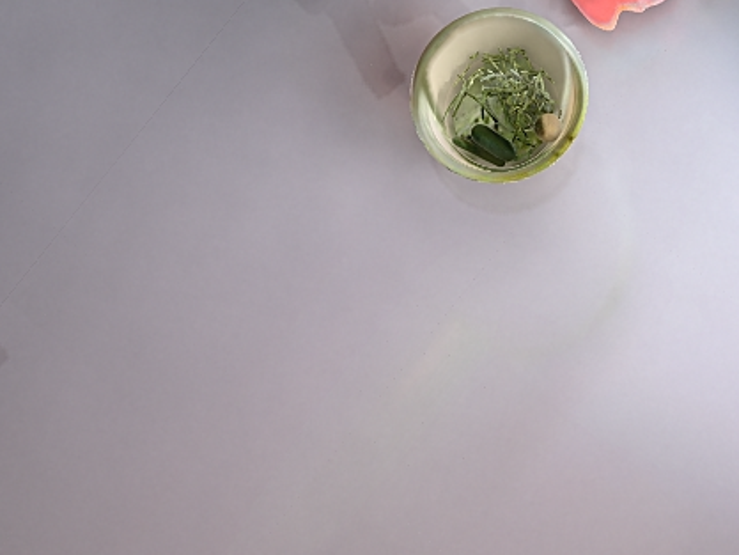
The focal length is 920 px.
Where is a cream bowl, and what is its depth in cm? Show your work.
Location: (454, 38)
Endpoints: (436, 158), (562, 31)
Span in pixels = sqrt((562 - 436)^2 + (158 - 31)^2) = 179 px
True span: about 36.0 cm
Depth = focal length * true span / span in pixels = 920 * 36.0 / 179 = 185.0 cm
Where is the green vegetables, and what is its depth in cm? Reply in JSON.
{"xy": [495, 68], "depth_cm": 194.8}
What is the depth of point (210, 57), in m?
2.052
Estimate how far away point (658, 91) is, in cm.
196.6
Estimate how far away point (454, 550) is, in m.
1.944
